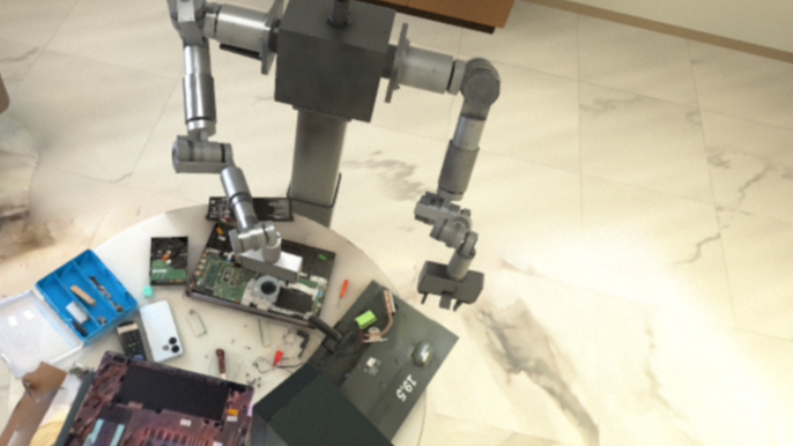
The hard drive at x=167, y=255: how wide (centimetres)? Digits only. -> 10
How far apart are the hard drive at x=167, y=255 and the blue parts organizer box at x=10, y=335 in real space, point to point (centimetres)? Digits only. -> 43
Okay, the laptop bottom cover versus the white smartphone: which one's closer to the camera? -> laptop bottom cover
